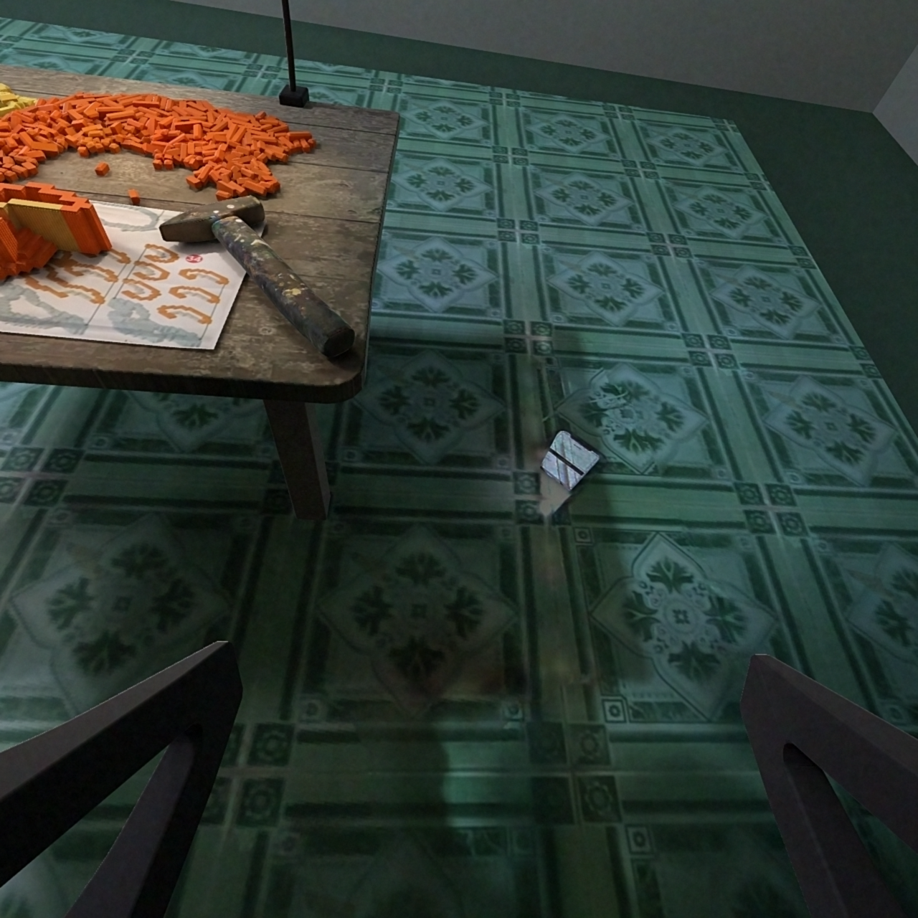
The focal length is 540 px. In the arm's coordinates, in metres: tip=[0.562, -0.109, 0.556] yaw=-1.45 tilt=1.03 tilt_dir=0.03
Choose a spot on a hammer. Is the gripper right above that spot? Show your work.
Hammer: pixel (305, 301)
Going straight down, the gripper lands at: (407, 811)
Error right in the picture: about -0.125 m
Error up in the picture: about 0.324 m
Picture right, in the arm's axes = (cos(yaw), sin(yaw)) = (cos(-1.45), sin(-1.45)) = (0.121, -0.993)
Picture up, in the arm's axes = (-sin(yaw), cos(yaw)) = (0.993, 0.121)
Move = error right * picture right + error up * picture up = -0.125 * (0.121, -0.993) + 0.324 * (0.993, 0.121) = (0.307, 0.163) m
Goal = tip + move = (0.562, -0.109) + (0.307, 0.163) = (0.869, 0.054) m
Length of the move = sqrt(0.307^2 + 0.163^2) = 0.348 m
Lined up (within 0.02 m)? 0.348 >= 0.02, so no
